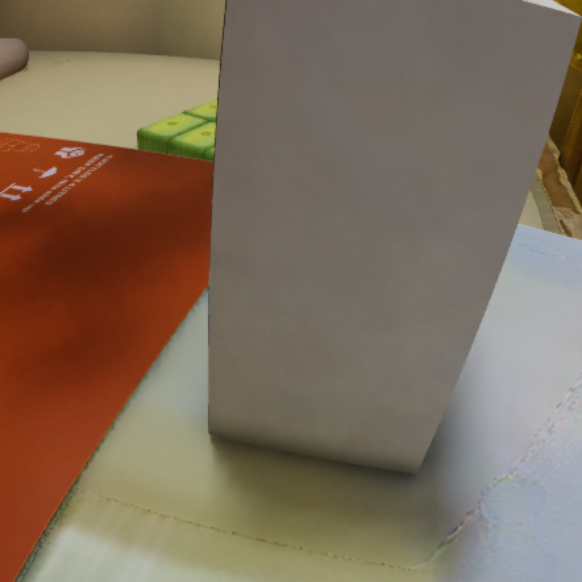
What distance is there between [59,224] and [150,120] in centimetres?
90.2

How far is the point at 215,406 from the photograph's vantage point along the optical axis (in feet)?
0.66

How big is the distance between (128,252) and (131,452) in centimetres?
13.7

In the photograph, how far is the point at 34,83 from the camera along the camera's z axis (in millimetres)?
1372

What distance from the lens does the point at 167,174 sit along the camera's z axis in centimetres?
38.5

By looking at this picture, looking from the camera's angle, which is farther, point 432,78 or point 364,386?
point 364,386

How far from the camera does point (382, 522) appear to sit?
18.7cm

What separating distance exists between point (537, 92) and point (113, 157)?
357mm

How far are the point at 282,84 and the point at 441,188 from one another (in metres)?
0.05

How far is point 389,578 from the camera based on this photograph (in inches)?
6.56

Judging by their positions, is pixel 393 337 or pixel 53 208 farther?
pixel 53 208

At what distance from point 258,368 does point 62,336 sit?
0.12 metres

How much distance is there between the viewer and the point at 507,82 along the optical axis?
0.11 metres

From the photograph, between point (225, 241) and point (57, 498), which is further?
point (57, 498)

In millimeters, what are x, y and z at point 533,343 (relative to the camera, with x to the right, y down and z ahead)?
(129, 27, 268)

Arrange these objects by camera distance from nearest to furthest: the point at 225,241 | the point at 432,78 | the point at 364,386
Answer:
the point at 432,78
the point at 225,241
the point at 364,386

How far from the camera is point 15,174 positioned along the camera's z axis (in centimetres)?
37.7

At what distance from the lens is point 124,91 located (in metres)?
1.31

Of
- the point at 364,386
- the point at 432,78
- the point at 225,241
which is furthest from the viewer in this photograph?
the point at 364,386

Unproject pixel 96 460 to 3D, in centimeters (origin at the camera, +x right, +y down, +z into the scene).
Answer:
(-7.7, 6.6, 19.8)

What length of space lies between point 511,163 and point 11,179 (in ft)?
1.20

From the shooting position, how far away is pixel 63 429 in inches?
8.06

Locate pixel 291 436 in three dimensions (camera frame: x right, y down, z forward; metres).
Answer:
(0.000, 0.055, 0.203)
